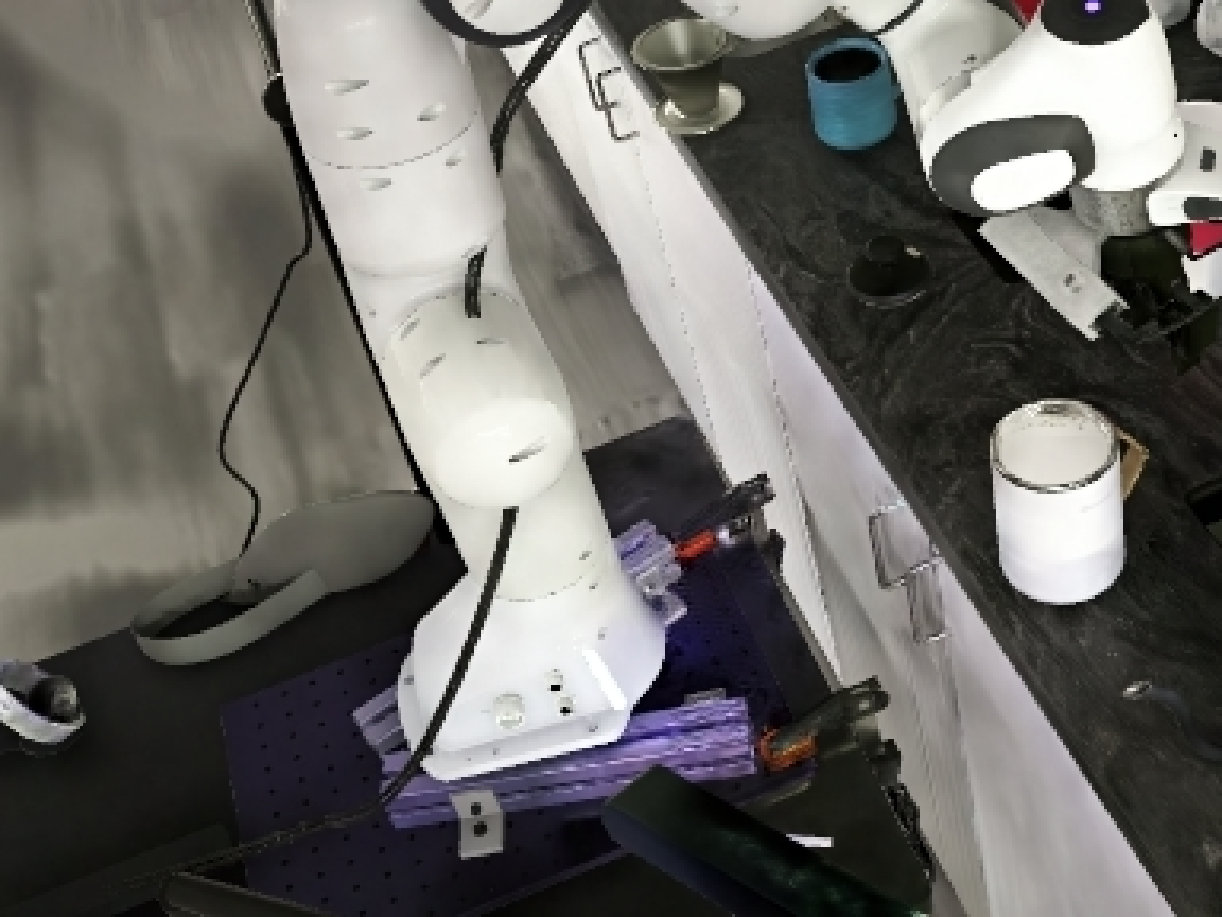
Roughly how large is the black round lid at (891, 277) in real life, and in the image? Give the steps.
Real size ≈ 6.1 cm
Edge pixels: (865, 251), (912, 298)
Size in pixels = √((912 − 865)² + (298 − 251)²) = 66 px
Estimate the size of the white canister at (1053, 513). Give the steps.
Real size ≈ 15.3 cm
Edge pixels: (1035, 598), (1078, 401)
Size in pixels = √((1078 − 1035)² + (598 − 401)²) = 202 px
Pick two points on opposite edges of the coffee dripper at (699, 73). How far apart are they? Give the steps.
Real size ≈ 12.4 cm
Edge pixels: (680, 16), (717, 126)
Size in pixels = √((717 − 680)² + (126 − 16)²) = 116 px
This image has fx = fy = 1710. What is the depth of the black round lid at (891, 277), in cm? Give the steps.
Depth = focal length × real size / size in pixels = 1710 × 6.1 / 66 = 158.0 cm
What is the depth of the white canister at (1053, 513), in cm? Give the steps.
Depth = focal length × real size / size in pixels = 1710 × 15.3 / 202 = 129.5 cm
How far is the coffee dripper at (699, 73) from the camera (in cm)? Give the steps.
Depth = focal length × real size / size in pixels = 1710 × 12.4 / 116 = 182.8 cm
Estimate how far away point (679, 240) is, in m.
2.20
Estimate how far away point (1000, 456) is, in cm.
125.7
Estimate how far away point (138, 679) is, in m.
1.56
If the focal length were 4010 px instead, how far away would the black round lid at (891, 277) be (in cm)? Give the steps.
Depth = focal length × real size / size in pixels = 4010 × 6.1 / 66 = 370.6 cm
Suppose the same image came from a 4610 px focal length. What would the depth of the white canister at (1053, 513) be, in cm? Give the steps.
Depth = focal length × real size / size in pixels = 4610 × 15.3 / 202 = 349.2 cm
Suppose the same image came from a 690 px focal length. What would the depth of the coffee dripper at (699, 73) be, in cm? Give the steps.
Depth = focal length × real size / size in pixels = 690 × 12.4 / 116 = 73.8 cm
